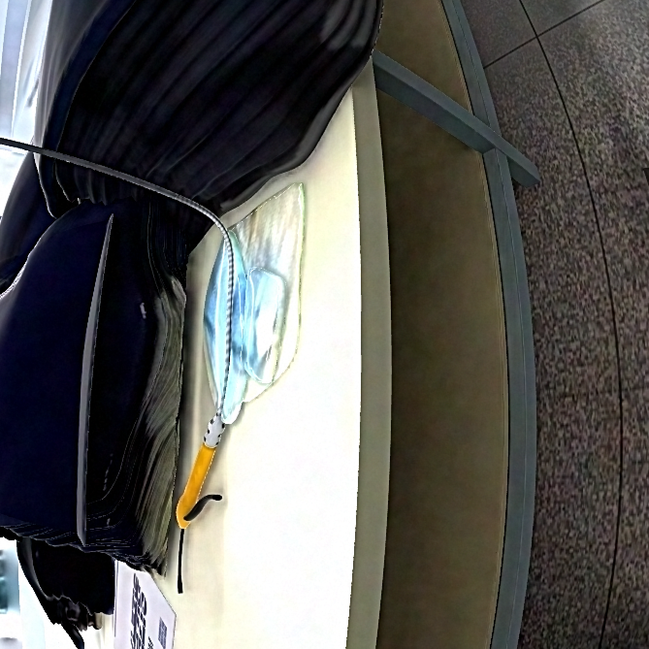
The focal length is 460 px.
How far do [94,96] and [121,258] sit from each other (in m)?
0.272

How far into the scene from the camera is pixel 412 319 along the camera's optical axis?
1103 mm

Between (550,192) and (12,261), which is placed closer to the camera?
(12,261)

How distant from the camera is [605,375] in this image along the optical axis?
905 millimetres

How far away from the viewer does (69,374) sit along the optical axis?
66.4 centimetres

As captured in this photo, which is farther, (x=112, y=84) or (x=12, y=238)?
(x=12, y=238)

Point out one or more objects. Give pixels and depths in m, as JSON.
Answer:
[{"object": "dark navy clothing", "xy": [44, 365], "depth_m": 0.676}]

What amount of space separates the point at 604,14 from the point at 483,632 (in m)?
1.556

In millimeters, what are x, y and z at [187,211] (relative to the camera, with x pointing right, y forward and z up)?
(-223, 724, 189)

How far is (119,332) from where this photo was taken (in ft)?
2.266

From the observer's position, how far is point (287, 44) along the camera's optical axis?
439 millimetres

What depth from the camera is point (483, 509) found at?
843mm

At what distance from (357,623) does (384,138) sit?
4.089 feet

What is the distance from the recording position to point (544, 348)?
104.8 cm

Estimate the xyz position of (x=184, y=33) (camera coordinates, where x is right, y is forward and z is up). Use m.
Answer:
(-0.141, 0.417, 0.320)

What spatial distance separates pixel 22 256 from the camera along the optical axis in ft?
2.786

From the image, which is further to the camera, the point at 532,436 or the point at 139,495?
the point at 532,436

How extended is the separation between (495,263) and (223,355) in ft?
2.062
